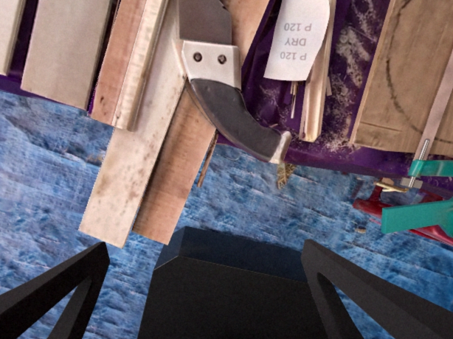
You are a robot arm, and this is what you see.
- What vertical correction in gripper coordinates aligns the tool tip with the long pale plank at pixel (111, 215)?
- down: 6.9 centimeters
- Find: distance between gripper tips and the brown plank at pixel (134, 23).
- 24.9 centimeters
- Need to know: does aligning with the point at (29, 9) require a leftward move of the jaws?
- yes
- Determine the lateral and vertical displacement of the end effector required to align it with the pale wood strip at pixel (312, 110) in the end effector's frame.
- right: 13.3 centimeters, up: 4.8 centimeters
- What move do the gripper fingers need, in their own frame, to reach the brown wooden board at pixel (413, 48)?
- right: 21.7 centimeters, up: 11.3 centimeters, forward: 15.5 centimeters
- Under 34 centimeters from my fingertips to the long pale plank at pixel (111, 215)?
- yes
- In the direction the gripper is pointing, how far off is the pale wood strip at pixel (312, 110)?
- 17.7 centimeters
